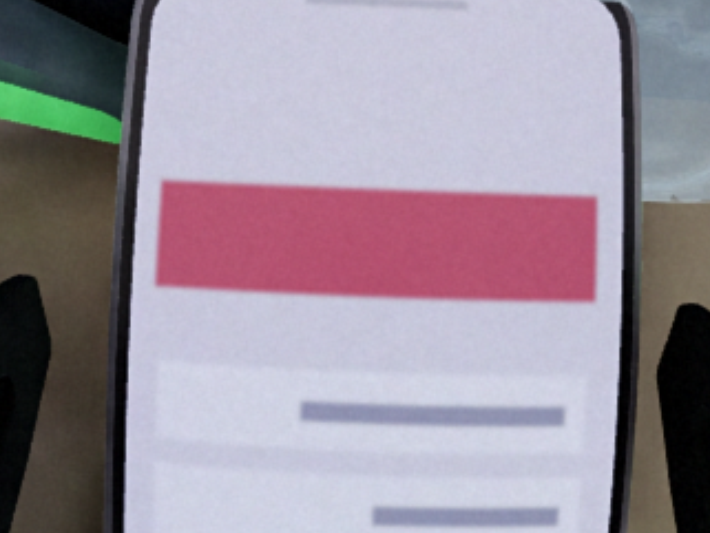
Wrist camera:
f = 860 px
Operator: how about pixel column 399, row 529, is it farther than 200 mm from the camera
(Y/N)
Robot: N
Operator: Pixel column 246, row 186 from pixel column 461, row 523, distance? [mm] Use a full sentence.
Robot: distance from pixel column 246, row 186 to pixel column 461, row 523 is roughly 55 mm
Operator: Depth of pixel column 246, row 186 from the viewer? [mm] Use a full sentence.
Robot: Pixel column 246, row 186 lies at roughly 117 mm from the camera.
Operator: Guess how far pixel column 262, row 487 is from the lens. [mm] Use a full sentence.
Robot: The camera sees pixel column 262, row 487 at a depth of 116 mm.
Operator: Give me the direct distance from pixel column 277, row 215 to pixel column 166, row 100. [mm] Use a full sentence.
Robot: The direct distance between pixel column 277, row 215 and pixel column 166, row 100 works out to 23 mm.
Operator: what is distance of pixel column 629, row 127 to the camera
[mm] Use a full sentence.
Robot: In camera coordinates, pixel column 629, row 127 has a depth of 118 mm.
